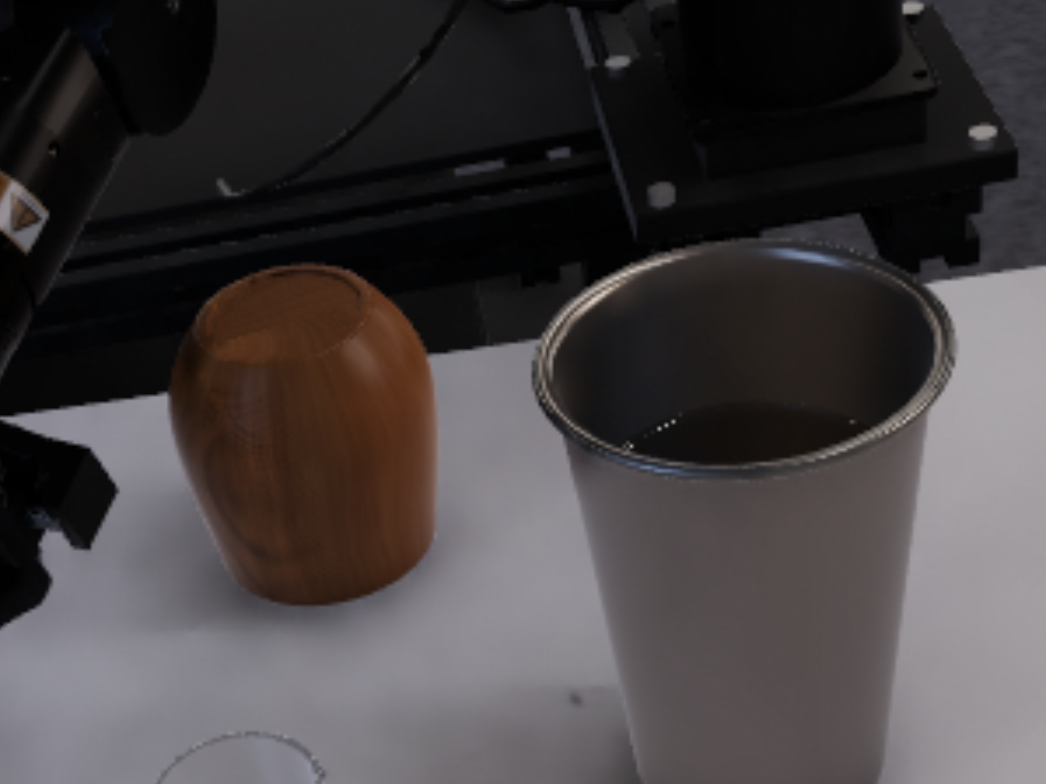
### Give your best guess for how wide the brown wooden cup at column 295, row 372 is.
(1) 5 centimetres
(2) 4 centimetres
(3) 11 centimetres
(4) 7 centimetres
4

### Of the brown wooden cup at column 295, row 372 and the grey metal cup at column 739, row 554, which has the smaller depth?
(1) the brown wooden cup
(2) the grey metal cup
2

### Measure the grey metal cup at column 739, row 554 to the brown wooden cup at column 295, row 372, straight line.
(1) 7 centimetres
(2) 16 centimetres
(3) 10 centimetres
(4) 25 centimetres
2

